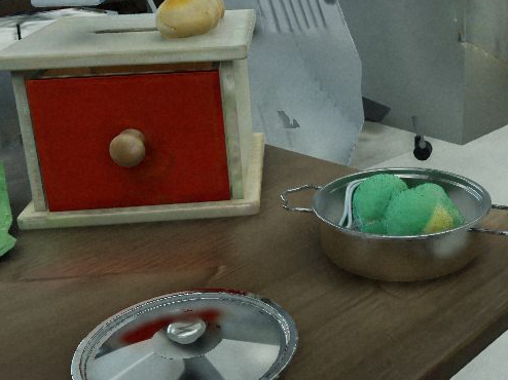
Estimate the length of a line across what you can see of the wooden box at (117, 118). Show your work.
True size: about 14.8 cm
Edge pixels: (19, 125), (250, 110)
Size in the image = sqrt((250 - 19)^2 + (125 - 110)^2) = 231 px
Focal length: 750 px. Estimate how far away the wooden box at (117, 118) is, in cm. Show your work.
Depth = focal length * true size / size in the image = 750 * 14.8 / 231 = 48.1 cm
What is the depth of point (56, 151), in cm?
45.3
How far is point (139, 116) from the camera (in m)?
0.451
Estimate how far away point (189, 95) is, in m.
0.450
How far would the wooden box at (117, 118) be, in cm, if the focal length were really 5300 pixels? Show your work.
Depth = focal length * true size / size in the image = 5300 * 14.8 / 231 = 339.6 cm
